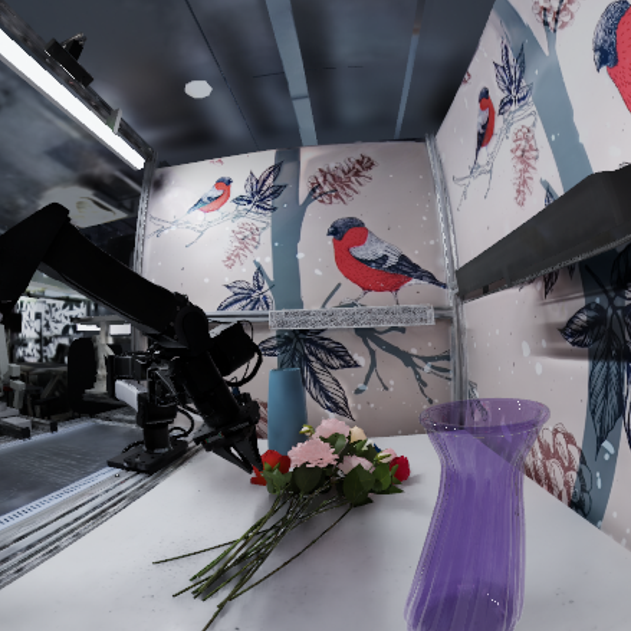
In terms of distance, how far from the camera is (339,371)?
992 mm

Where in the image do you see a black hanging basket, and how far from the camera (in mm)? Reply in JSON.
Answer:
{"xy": [590, 223], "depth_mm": 195}

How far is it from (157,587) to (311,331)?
0.803 meters

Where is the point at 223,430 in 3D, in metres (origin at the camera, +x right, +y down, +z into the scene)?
(-0.130, 0.163, 0.453)

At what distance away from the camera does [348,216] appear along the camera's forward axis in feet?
3.369

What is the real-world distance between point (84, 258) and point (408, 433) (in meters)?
0.929

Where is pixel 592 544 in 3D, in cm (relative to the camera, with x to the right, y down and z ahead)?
(33.2, 28.0, 24.8)

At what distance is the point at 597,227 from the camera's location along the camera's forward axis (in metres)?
0.187

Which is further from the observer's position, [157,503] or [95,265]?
[157,503]

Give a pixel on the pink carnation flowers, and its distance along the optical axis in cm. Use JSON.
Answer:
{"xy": [318, 446], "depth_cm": 52.1}

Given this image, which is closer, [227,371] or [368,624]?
[368,624]

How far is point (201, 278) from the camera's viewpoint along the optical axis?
41.63 inches

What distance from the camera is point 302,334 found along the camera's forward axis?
1.012m

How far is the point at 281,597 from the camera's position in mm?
273

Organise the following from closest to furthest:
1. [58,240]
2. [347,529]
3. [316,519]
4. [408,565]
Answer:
[58,240]
[408,565]
[347,529]
[316,519]

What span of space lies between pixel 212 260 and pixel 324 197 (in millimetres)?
413

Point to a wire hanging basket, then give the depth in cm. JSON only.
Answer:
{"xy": [272, 321], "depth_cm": 93.2}

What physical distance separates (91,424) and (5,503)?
66.8 cm

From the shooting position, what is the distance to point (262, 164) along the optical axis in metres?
1.076

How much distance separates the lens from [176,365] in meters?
0.439
